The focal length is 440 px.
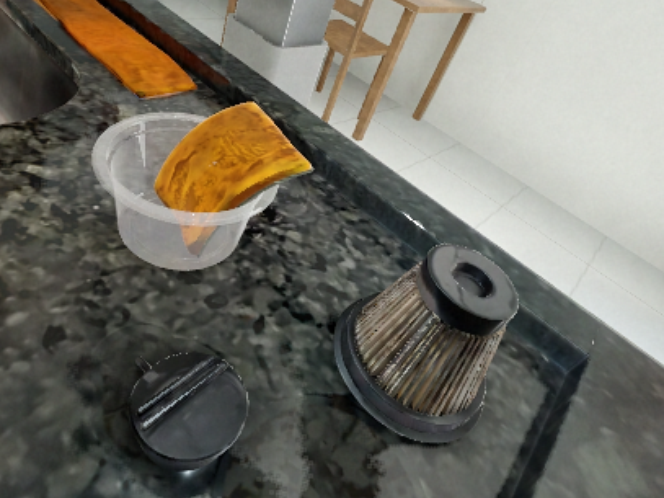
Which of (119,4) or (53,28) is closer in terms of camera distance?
(53,28)

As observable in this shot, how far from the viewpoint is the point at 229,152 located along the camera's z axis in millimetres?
264

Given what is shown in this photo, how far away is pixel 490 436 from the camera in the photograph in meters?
0.266

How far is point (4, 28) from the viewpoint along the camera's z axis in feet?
1.529

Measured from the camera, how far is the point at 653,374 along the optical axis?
318 mm

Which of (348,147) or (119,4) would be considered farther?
(119,4)

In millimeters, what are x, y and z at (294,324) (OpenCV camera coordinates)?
(-24, 44, 272)

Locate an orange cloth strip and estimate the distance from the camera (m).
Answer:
(113, 43), 0.434 m

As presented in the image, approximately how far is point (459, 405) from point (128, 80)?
384 mm

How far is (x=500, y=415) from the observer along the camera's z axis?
0.915ft

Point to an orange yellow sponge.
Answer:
[232, 160]

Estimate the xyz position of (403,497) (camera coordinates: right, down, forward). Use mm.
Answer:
(32, 116, 225)

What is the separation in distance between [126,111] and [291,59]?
17.17 inches

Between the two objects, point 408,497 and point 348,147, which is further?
point 348,147

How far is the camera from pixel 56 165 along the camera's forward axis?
0.294 m

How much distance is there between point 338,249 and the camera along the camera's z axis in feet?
1.094

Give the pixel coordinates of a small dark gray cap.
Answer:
(196, 430)

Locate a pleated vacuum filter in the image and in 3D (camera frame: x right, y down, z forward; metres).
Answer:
(454, 317), at (0.056, 0.031, 0.219)

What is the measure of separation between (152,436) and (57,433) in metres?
0.045

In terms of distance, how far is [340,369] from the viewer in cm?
25.8

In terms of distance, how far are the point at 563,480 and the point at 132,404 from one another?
20.7 cm

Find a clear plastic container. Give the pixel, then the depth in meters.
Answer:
(115, 167), 0.254 meters
